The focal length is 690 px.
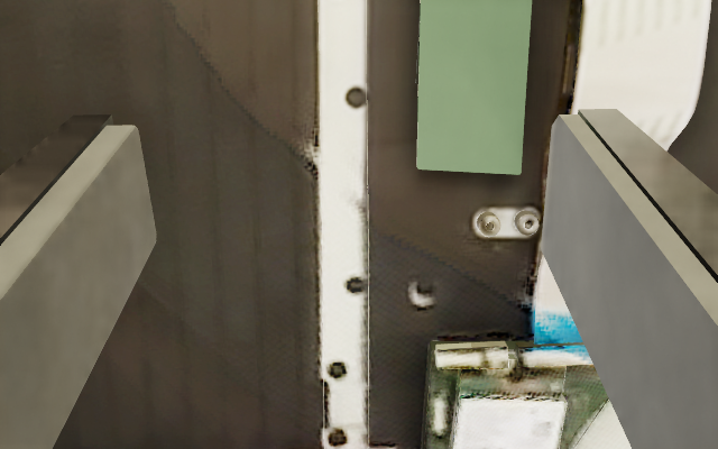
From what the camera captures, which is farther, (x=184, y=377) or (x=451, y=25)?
(x=184, y=377)

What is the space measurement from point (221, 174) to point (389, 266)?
38 mm

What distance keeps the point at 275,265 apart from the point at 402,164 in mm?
32

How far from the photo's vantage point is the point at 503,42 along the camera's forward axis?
0.12 meters

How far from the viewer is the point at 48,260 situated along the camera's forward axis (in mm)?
51

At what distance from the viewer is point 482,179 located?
13.4 centimetres

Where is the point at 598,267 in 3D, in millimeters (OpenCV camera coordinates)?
(21, 4, 59)

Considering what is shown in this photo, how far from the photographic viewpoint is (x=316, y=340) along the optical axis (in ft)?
0.47

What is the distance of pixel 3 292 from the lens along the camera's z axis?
0.148ft

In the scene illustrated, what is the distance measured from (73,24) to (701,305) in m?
0.12

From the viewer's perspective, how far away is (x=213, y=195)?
0.14m

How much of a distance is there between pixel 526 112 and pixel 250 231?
58 millimetres

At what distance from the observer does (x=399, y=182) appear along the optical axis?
0.13m

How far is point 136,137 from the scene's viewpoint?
7.2 centimetres

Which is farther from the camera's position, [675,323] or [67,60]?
[67,60]

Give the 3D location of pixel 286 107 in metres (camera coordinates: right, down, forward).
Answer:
(-0.014, -0.022, 0.130)
